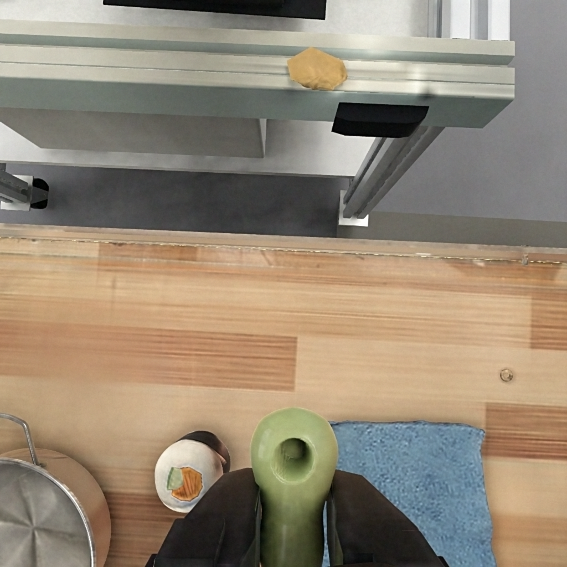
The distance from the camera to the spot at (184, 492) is seventeen centimetres.
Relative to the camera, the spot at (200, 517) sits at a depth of eight centimetres.
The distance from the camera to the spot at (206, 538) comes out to seven centimetres.
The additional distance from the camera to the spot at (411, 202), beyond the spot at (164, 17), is forty-six centimetres.
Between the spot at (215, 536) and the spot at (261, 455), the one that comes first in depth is the spot at (215, 536).
